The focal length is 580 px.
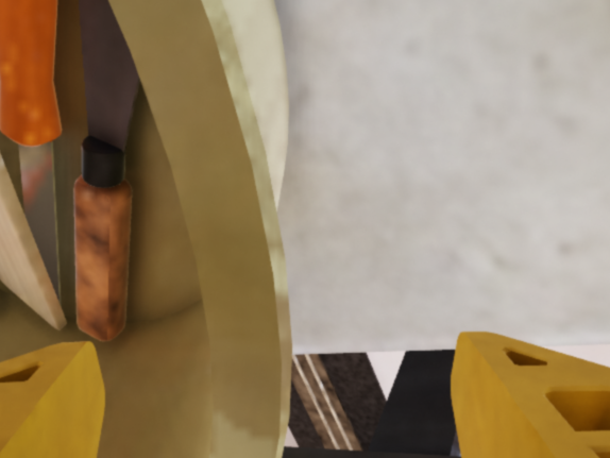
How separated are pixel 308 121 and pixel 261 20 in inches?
1.85

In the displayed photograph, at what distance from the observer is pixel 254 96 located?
4.81 inches

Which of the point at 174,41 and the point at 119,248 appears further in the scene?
the point at 119,248

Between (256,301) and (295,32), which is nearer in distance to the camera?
(256,301)

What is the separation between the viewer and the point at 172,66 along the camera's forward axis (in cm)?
7.2

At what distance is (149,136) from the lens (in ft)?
0.685

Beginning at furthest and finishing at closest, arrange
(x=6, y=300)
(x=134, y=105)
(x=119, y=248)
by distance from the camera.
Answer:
(x=6, y=300), (x=119, y=248), (x=134, y=105)

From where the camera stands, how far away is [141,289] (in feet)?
0.839

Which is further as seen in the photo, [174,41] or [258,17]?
[258,17]

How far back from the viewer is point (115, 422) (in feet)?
0.760

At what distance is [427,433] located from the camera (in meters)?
0.287

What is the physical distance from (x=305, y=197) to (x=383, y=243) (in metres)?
0.031

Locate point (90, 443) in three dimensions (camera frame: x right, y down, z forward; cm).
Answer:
(-3.2, 3.2, 9.1)

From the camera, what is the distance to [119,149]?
207mm

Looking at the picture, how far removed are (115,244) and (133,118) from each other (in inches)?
2.01

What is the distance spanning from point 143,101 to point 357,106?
0.253 ft

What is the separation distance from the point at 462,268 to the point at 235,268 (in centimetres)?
12.1

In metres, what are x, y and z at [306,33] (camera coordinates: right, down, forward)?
(0.000, -0.058, 0.169)

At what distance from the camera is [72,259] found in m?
0.265

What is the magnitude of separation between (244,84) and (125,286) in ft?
0.640

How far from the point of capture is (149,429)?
211 millimetres

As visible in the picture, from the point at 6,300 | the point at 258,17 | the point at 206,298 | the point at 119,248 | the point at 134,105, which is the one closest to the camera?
the point at 206,298

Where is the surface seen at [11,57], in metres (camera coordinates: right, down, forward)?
(-0.097, -0.057, 0.192)
